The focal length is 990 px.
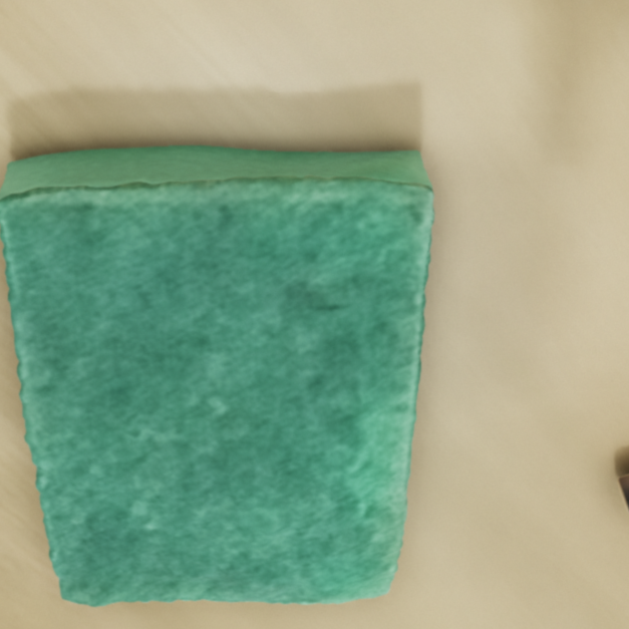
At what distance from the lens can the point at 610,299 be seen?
16.7 cm

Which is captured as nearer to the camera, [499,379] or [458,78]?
[458,78]

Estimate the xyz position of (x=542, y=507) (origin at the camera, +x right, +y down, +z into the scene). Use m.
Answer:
(0.043, 0.036, 0.192)

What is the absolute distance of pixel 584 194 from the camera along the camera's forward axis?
0.512 feet

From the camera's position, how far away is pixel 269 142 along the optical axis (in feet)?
0.49

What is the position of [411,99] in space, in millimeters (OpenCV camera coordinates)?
(14, -32, 146)

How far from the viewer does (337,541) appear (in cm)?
16.8

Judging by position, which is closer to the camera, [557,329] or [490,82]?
[490,82]

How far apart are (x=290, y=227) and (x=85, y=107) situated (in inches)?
1.41

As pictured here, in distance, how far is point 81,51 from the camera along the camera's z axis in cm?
14.0

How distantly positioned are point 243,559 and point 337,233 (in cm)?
6.3

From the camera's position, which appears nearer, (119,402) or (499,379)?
(119,402)

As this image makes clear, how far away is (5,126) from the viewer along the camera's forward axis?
145 mm

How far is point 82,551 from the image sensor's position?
171mm

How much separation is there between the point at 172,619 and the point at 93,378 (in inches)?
2.97

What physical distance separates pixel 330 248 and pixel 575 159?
4.1 cm

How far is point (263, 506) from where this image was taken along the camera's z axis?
16.3cm

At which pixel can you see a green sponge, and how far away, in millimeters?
(203, 326), 147 millimeters
